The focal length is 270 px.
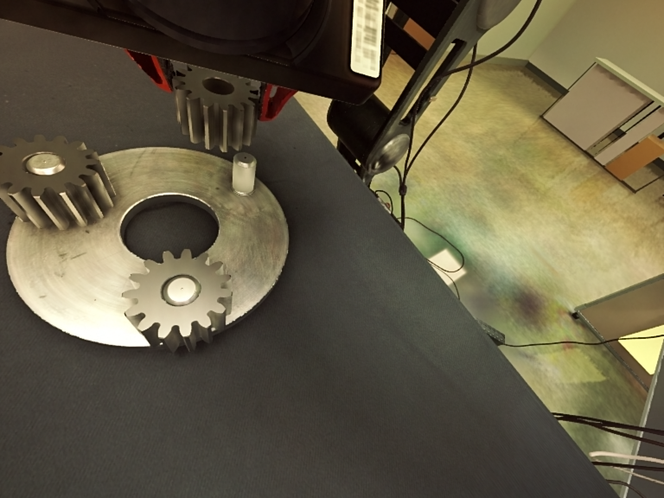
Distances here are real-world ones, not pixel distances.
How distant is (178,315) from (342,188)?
0.166 m

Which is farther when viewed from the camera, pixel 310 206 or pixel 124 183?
pixel 310 206

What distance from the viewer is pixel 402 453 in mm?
141

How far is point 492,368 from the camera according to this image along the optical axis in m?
0.186

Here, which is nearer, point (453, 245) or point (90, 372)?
point (90, 372)

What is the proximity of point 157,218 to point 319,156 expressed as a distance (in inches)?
5.64

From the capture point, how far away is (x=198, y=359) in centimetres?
13.4

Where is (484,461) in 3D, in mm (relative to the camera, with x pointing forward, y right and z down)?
(152, 85, 119)

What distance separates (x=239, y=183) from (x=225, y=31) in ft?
0.399

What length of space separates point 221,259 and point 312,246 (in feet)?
0.204

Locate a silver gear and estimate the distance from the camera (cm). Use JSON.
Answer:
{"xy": [205, 92], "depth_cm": 13.5}

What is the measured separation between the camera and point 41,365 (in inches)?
4.54

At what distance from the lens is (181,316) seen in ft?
0.369

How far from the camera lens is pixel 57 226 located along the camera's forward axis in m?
0.135

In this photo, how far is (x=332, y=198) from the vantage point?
22.7cm

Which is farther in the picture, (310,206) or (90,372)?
(310,206)

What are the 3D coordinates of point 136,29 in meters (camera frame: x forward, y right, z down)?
(0.069, -0.050, -0.056)

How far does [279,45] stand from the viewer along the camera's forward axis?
3.07 inches
